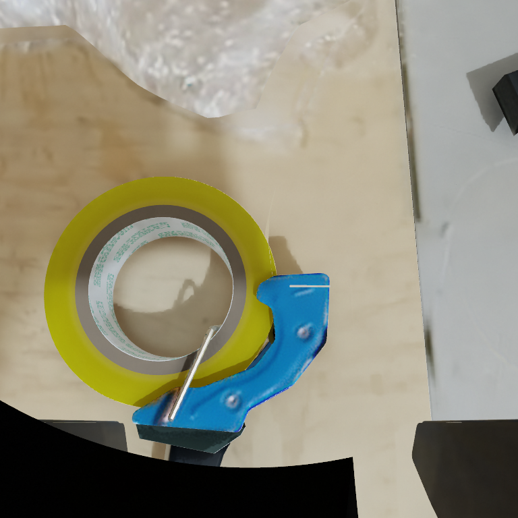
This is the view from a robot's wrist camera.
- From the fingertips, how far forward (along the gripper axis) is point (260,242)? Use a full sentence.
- The remaining forward travel before the fingers are even with point (260,242) is 0.140 meters.
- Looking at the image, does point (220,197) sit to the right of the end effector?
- nope
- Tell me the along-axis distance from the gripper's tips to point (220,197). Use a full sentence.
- The along-axis distance from the fingertips to point (220,197) works out to 0.153 meters.
